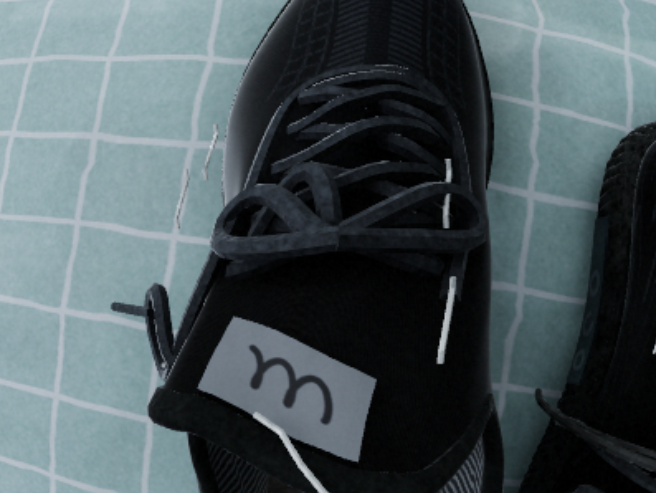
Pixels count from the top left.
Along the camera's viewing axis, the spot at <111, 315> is 202 millimetres out.
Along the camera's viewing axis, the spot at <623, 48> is 205 millimetres out.
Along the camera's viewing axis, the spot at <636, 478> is 118 millimetres out.
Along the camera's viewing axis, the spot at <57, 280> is 205 millimetres out.
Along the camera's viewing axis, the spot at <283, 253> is 99 millimetres out.
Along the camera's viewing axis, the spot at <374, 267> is 110 millimetres out.
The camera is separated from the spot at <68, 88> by 212 millimetres.
